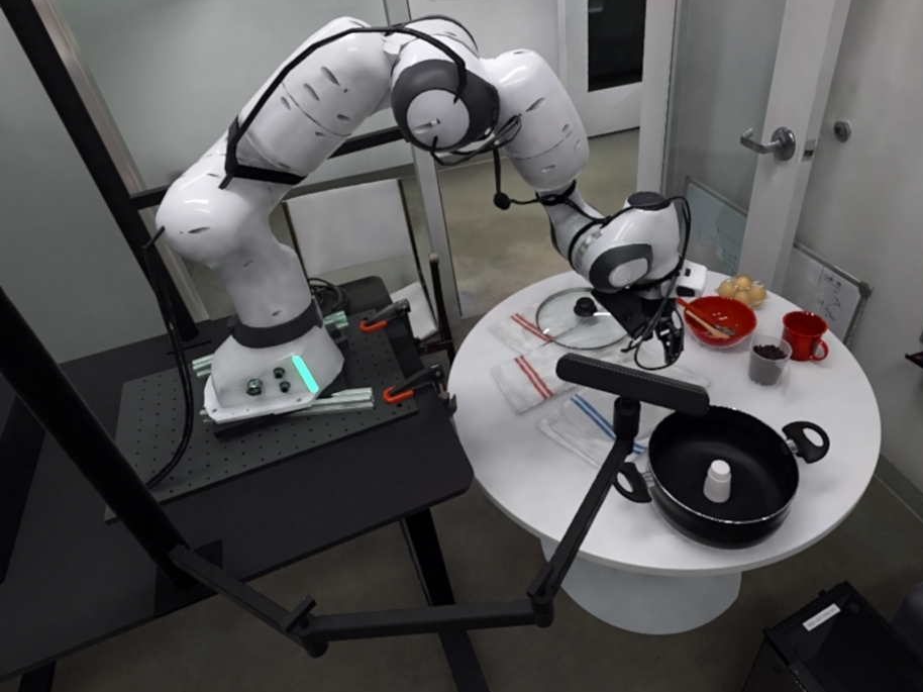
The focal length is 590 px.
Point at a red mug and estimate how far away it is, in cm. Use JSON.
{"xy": [803, 342], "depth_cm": 126.8}
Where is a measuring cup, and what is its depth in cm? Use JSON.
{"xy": [761, 371], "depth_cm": 122.1}
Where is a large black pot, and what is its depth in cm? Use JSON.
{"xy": [682, 449], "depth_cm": 112.4}
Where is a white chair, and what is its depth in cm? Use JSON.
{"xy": [342, 212], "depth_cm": 217.3}
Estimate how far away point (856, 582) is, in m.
1.599
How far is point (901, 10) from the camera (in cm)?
141.1
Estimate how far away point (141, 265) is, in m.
1.032
